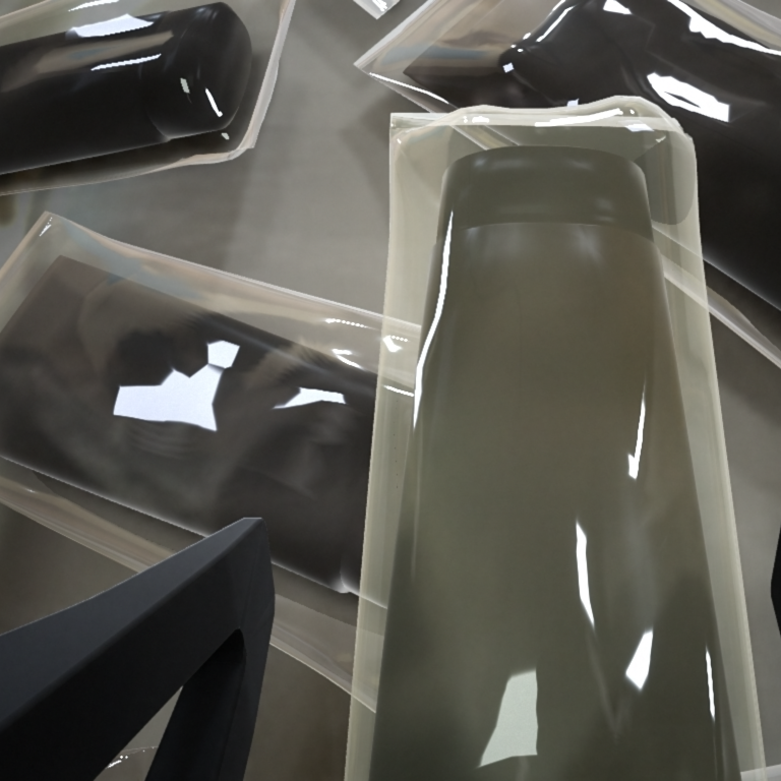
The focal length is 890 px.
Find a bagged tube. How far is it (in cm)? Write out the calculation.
Location: (567, 371)
Edge pixels: (372, 438), (724, 438)
Size in the image = 724 − 372 = 352 px
True size ≈ 5.1 cm
Distance from the camera = focal length × true size / size in the image = 890 × 5.1 / 352 = 12.9 cm
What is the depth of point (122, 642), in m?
0.071
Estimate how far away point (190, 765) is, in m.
0.094
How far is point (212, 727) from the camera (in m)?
0.097
